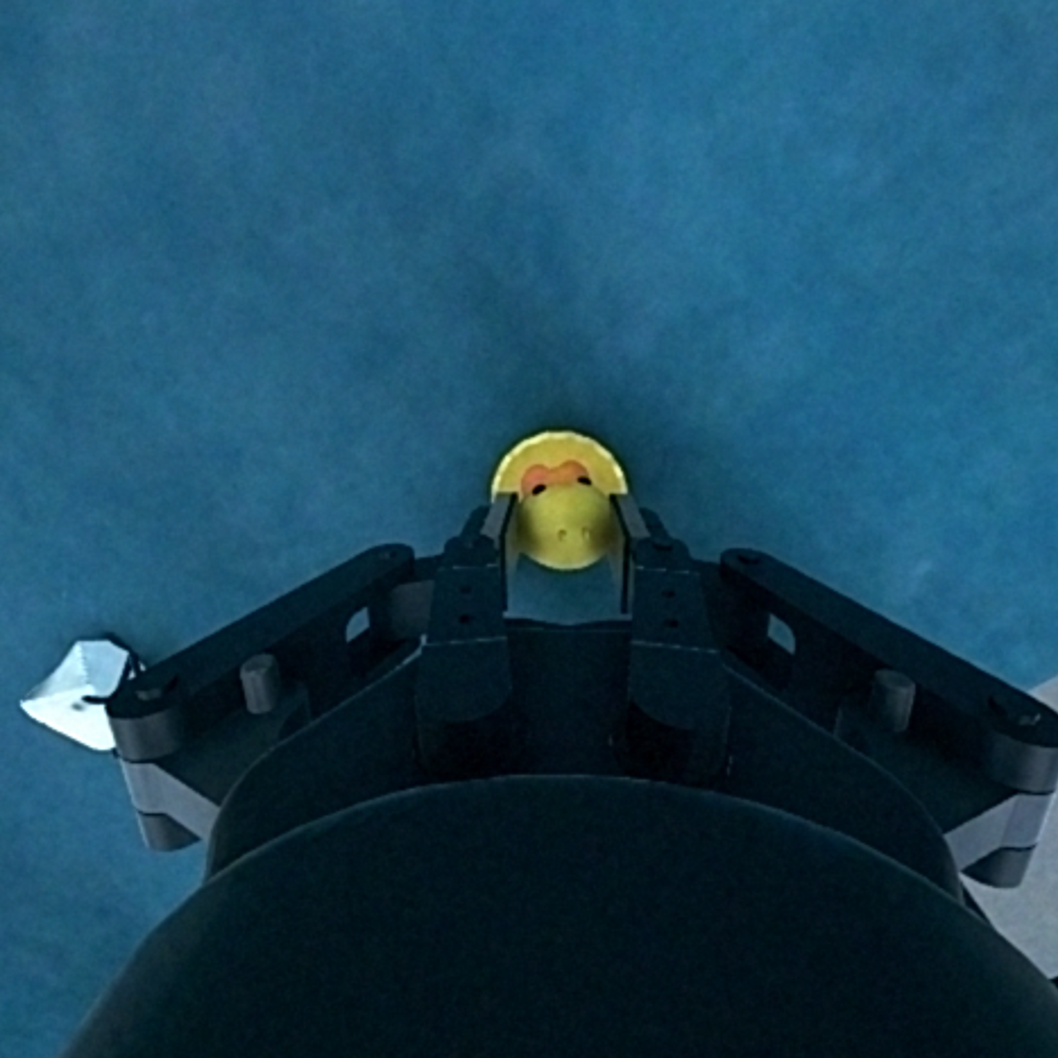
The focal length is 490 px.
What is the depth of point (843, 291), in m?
0.17
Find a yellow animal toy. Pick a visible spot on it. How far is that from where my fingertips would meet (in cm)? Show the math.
Where the fingertips would meet: at (564, 530), depth ≈ 15.6 cm
Yellow animal toy: at (565, 495), depth ≈ 14.9 cm
Ahead = object depth - fingertip depth = 14.9 - 15.6 = -0.7 cm
Right of the fingertips ≈ 0.0 cm
Down from the fingertips ≈ -1.1 cm
Straight-line distance = √(ahead² + right² + down²) = √((-0.7)² + 0.0² + (-1.1)²) = 1.3 cm
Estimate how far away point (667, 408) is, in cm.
18.0
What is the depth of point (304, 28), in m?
0.15
